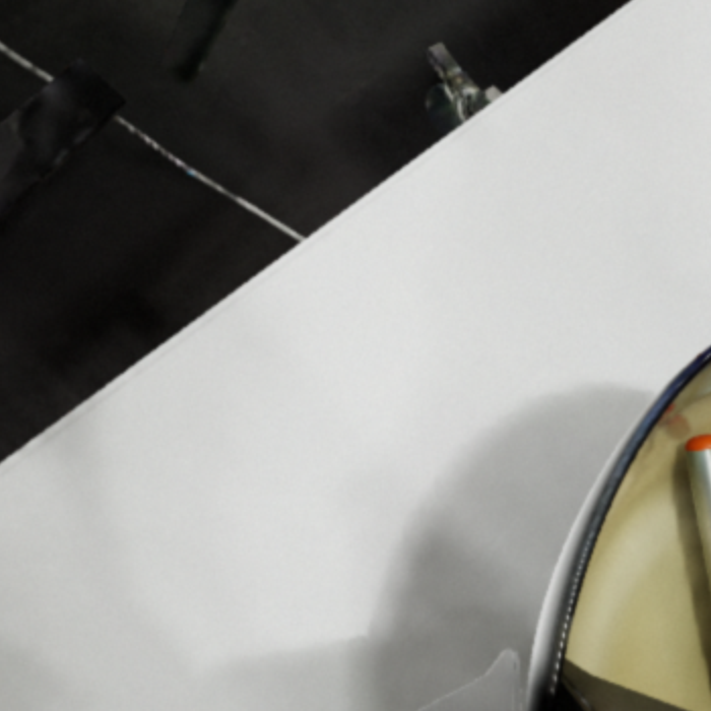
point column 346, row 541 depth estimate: 24.2 centimetres
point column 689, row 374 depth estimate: 16.1 centimetres
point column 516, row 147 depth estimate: 29.3 centimetres
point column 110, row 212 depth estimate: 96.4 centimetres
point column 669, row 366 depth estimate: 31.0 centimetres
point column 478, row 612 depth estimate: 25.6 centimetres
